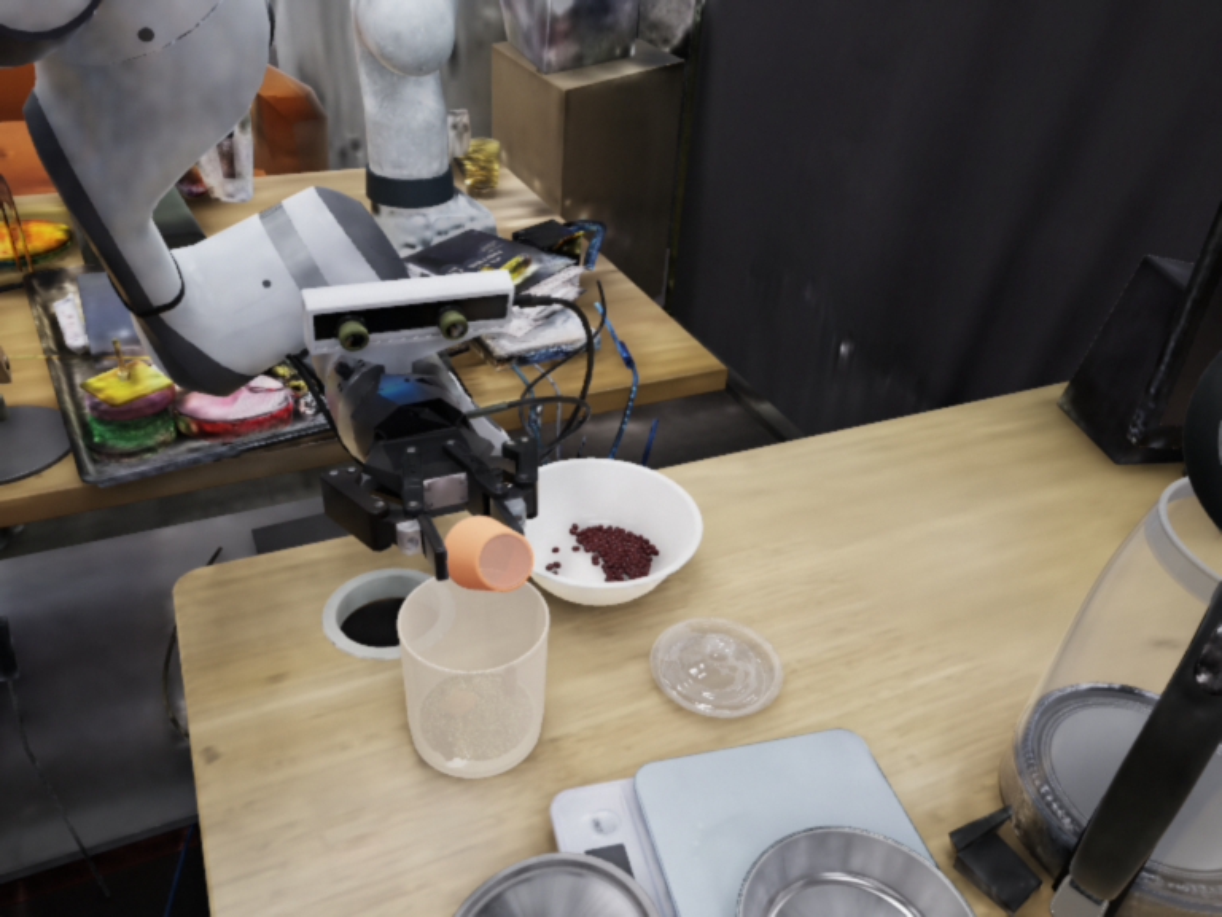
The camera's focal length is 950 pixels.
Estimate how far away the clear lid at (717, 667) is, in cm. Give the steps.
Real span ≈ 9.0 cm
Edge pixels: (651, 667), (782, 667)
Span in pixels = 782 − 651 = 131 px
Distance from the camera = focal length × real span / span in pixels = 950 × 9.0 / 131 = 65.3 cm
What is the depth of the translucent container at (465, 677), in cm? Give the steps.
Real span ≈ 8.4 cm
Edge pixels: (402, 674), (545, 682)
Span in pixels = √((545 − 402)² + (682 − 674)²) = 143 px
Distance from the camera = focal length × real span / span in pixels = 950 × 8.4 / 143 = 55.8 cm
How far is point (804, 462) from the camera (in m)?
0.89
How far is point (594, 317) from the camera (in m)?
1.31
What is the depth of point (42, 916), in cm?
124.6
